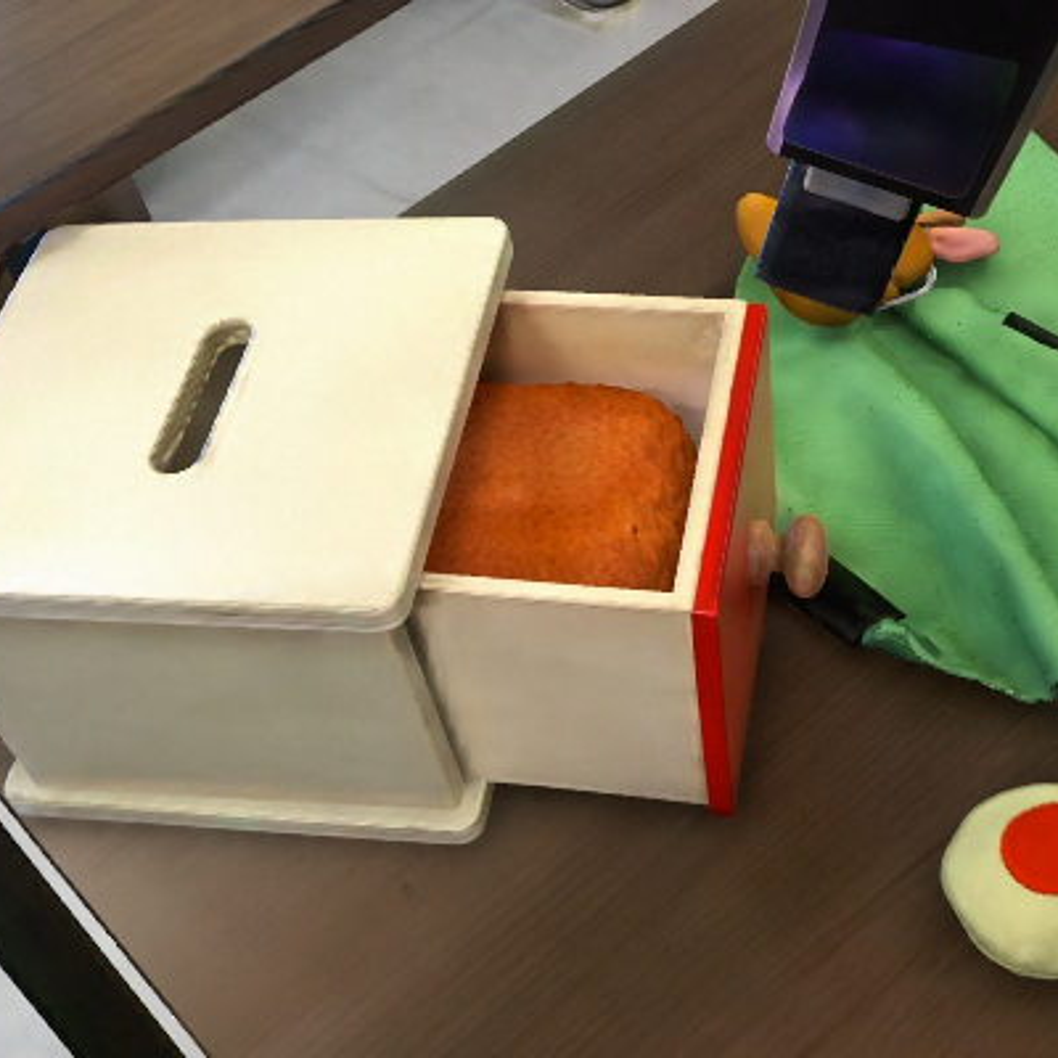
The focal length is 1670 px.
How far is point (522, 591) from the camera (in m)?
0.411
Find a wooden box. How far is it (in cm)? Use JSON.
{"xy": [252, 501], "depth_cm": 42.7}
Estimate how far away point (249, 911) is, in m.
0.476
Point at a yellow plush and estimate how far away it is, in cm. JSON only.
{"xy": [1035, 842], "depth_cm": 41.1}
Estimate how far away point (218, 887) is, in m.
0.483
